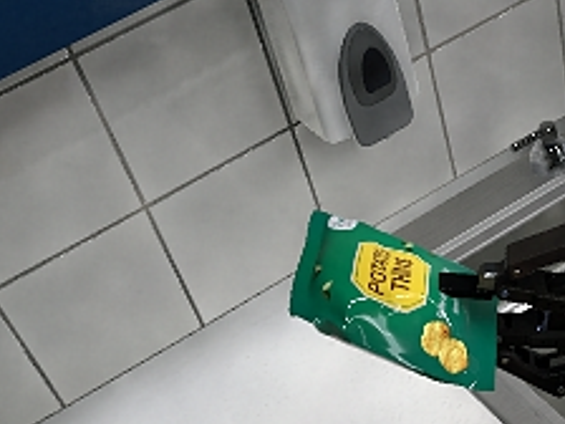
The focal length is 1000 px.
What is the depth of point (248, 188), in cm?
122.2
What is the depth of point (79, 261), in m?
1.159
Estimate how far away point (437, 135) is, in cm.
132.5
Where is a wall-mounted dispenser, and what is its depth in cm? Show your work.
Location: (372, 97)
Edges: (356, 22), (385, 138)
Span in the image = √((385 - 356)² + (138 - 22)²) = 120 px
Real span ≈ 14.0 cm
Distance from the camera = focal length × real span / span in the image = 1000 × 14.0 / 120 = 116.7 cm
